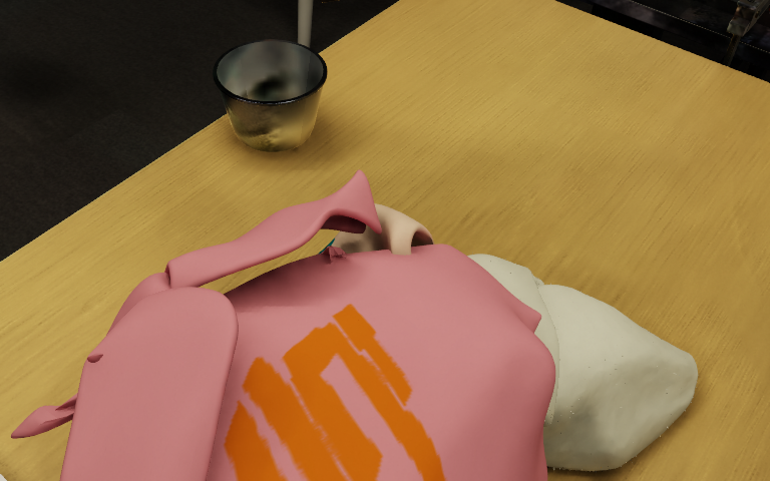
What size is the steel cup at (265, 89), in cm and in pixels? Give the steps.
Real size: about 8.4 cm
Edge pixels: (250, 147), (278, 40)
Size in pixels = sqrt((278 - 250)^2 + (147 - 40)^2) = 111 px
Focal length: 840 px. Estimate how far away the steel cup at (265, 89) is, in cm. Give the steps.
Distance from the camera = focal length * real size / size in pixels = 840 * 8.4 / 111 = 63.6 cm
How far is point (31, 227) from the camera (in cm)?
156.5
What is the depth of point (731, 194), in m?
0.602
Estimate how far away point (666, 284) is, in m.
0.537
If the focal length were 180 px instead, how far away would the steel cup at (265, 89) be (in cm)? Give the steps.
Distance from the camera = focal length * real size / size in pixels = 180 * 8.4 / 111 = 13.6 cm
